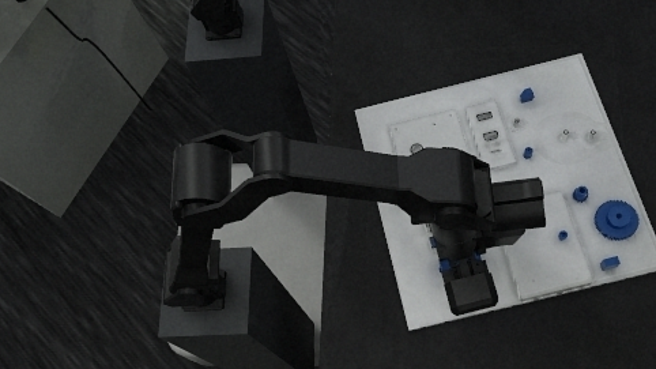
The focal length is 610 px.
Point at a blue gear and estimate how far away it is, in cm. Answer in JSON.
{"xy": [618, 221], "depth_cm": 89.3}
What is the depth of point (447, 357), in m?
0.88
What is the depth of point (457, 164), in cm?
62.5
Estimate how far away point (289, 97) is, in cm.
129.7
